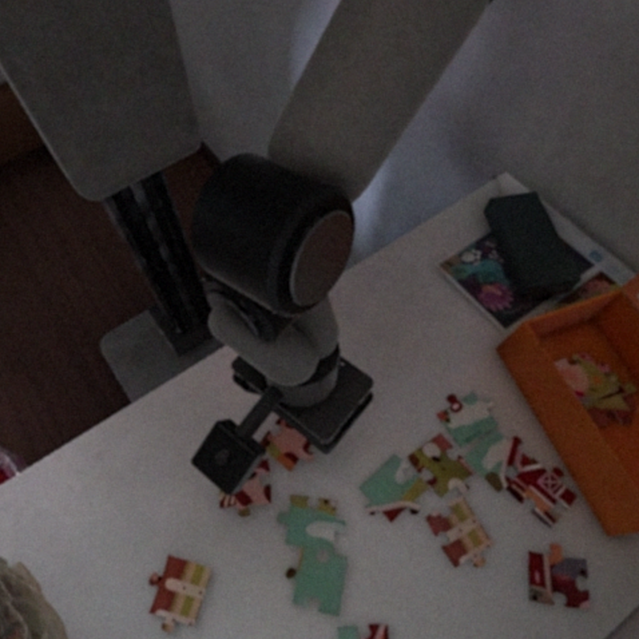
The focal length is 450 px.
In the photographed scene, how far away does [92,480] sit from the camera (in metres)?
0.437

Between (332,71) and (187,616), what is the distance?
0.435m

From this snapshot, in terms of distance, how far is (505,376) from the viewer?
51.5 centimetres

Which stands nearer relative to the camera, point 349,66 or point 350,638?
point 349,66

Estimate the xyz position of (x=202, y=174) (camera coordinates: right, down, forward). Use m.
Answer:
(-0.441, -0.524, 1.711)

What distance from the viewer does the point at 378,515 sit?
43.2 centimetres

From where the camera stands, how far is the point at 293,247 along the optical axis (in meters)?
0.195

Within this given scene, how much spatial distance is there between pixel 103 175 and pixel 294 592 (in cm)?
49.3

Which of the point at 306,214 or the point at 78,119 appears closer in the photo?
the point at 306,214

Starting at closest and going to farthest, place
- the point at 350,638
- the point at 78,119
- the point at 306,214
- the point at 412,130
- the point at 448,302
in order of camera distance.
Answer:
the point at 306,214 → the point at 350,638 → the point at 78,119 → the point at 448,302 → the point at 412,130

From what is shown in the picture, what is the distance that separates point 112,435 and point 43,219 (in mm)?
1439

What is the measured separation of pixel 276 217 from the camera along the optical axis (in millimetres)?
190

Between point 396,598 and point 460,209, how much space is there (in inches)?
19.07

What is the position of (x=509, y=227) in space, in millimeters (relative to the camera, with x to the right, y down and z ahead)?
(232, -107, 589)

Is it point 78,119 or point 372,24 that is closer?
point 372,24

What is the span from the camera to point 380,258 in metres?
0.593

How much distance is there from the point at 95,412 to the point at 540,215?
1189 millimetres

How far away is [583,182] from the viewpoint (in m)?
0.594

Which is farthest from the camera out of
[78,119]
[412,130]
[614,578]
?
[412,130]

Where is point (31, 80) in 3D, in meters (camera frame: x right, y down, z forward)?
(-0.261, -0.211, 0.413)

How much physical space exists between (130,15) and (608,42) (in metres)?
0.464

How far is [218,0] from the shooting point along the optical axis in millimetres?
1094

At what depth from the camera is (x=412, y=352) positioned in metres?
0.527
